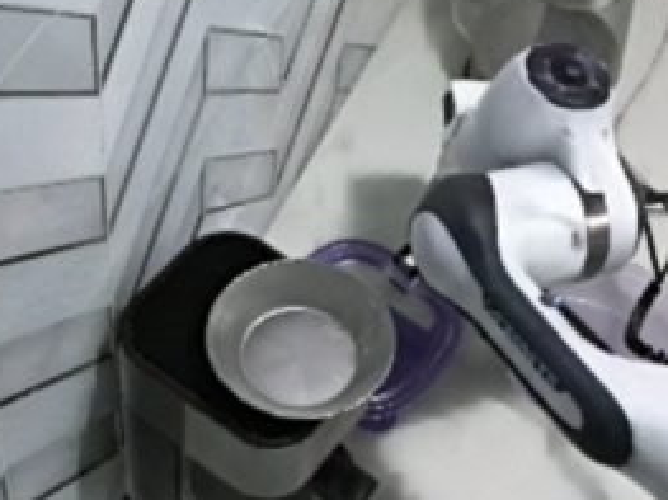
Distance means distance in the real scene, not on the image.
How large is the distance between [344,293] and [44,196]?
28.1cm

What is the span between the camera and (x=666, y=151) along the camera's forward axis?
1.653 meters

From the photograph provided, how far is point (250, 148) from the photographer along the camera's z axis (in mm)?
1382

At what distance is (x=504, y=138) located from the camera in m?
1.248

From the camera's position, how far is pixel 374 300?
117.7cm

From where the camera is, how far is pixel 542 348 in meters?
1.123

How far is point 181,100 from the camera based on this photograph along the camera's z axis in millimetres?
1155

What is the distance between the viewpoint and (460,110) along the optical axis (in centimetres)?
135.1

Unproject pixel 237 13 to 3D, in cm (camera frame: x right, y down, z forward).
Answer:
(-7.1, -17.5, 120.2)

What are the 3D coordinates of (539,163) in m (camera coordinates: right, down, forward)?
(0.157, -0.066, 1.238)

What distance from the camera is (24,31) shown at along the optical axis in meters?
0.865

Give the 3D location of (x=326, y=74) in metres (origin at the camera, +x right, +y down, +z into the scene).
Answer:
(-0.007, -0.166, 1.540)

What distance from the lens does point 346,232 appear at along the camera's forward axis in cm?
156.2
